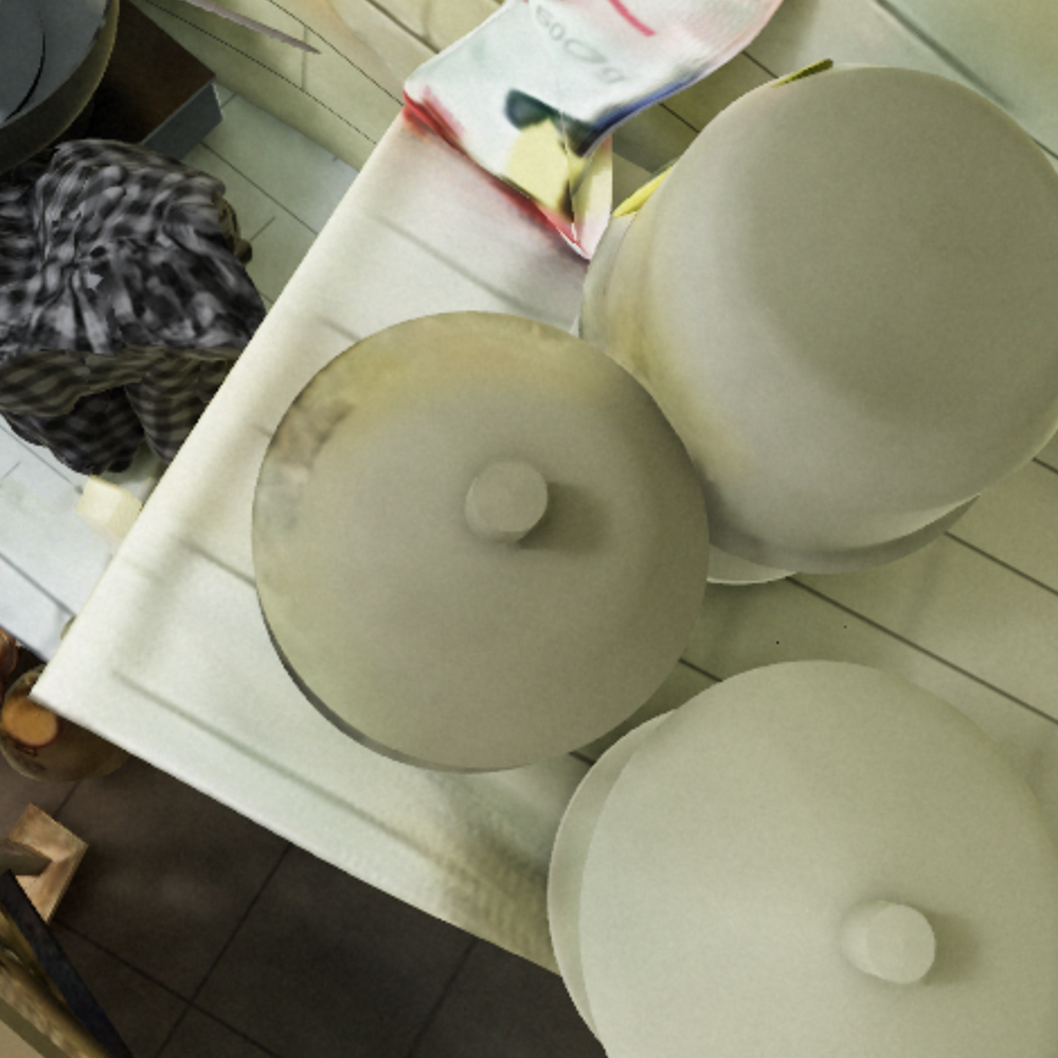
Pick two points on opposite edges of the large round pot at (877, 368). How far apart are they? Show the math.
True size ≈ 20.1 cm
Edges: (731, 104), (960, 517)
Size in the image = √((960 − 731)² + (517 − 104)²) = 472 px
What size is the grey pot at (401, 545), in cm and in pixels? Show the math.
True size ≈ 19.0 cm
Edges: (414, 317), (540, 760)
Size in the image = √((540 − 414)² + (760 − 317)²) = 461 px
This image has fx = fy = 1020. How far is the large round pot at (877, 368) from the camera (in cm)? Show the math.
Depth = focal length × true size ÷ size in the image = 1020 × 20.1 ÷ 472 = 43.4 cm
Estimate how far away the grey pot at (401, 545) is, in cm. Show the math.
Depth = focal length × true size ÷ size in the image = 1020 × 19.0 ÷ 461 = 42.0 cm
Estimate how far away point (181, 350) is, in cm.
60.7
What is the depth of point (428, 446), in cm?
39.9
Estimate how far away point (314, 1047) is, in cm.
142.3
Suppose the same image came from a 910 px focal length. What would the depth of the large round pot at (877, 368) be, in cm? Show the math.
Depth = focal length × true size ÷ size in the image = 910 × 20.1 ÷ 472 = 38.8 cm
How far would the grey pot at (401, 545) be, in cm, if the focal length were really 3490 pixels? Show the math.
Depth = focal length × true size ÷ size in the image = 3490 × 19.0 ÷ 461 = 143.8 cm
